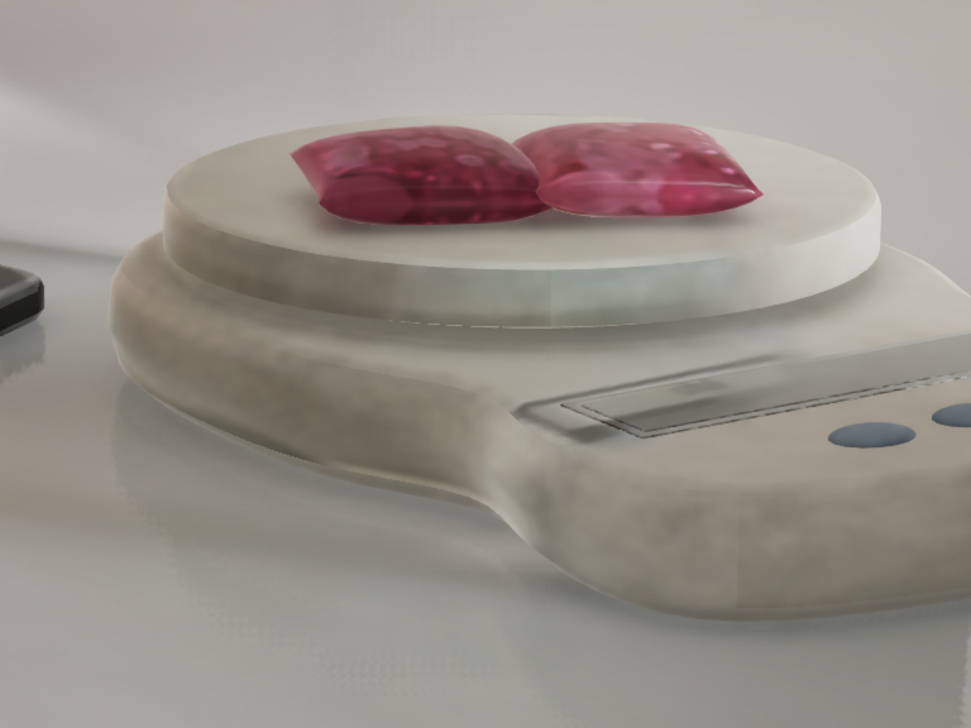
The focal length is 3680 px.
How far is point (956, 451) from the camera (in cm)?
59.1
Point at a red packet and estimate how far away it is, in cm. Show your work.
Position in the image: (492, 172)
Opposite edges: (303, 175), (538, 175)
Apparent span = 538 - 303 = 235 px
Physical span ≈ 4.4 cm
Depth = focal length × physical span / apparent span = 3680 × 4.4 / 235 = 68.9 cm
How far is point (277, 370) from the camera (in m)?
0.651
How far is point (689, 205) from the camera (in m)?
0.679
